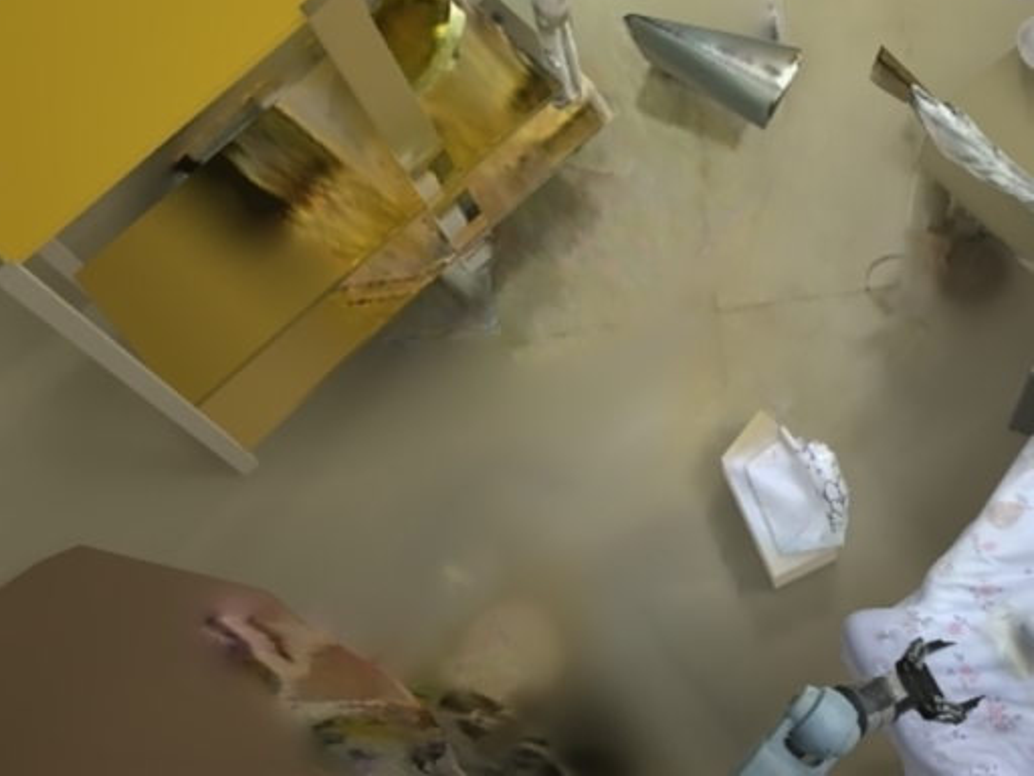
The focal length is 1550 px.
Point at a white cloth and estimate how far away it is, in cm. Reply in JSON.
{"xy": [798, 502], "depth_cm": 287.0}
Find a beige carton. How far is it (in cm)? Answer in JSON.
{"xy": [796, 566], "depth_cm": 286.0}
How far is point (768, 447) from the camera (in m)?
2.949
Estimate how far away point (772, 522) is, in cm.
287.8
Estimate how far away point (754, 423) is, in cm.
297.3
